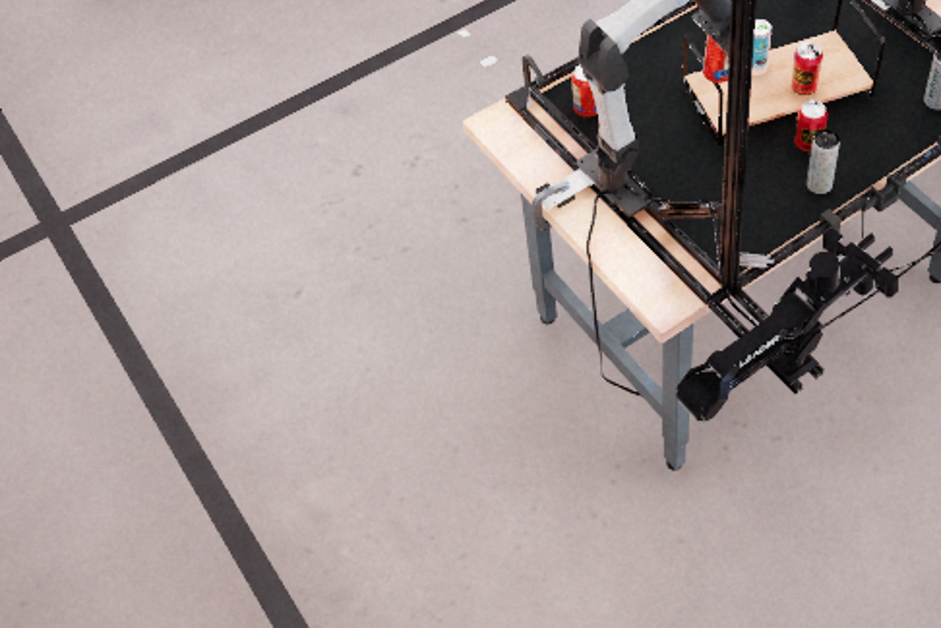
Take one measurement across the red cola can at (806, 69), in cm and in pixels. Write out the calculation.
Physical size ≈ 12.3 cm
Opposite edges: (803, 94), (810, 42)
Size in pixels = √((810 - 803)² + (94 - 42)²) = 52 px
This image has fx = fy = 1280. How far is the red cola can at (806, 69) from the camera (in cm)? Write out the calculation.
Distance = focal length × physical size / size in pixels = 1280 × 12.3 / 52 = 302.8 cm
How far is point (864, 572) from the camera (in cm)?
317.3
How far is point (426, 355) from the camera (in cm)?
359.9
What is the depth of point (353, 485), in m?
3.35
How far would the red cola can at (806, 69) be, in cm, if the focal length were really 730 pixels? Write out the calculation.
Distance = focal length × physical size / size in pixels = 730 × 12.3 / 52 = 172.7 cm
